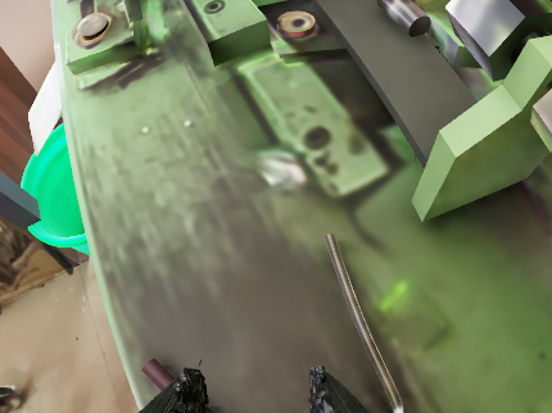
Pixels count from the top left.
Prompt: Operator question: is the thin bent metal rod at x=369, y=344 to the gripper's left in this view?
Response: no

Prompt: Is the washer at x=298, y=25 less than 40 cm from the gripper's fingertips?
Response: yes

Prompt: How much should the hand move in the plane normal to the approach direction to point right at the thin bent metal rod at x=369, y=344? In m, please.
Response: 0.039 right / 0.014 down

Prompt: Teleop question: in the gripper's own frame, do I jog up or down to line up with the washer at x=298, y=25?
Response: up

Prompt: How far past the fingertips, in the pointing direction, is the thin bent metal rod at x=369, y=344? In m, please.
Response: 0.035

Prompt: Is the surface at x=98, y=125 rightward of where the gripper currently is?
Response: no

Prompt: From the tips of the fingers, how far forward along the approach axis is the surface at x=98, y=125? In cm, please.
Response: 12.9

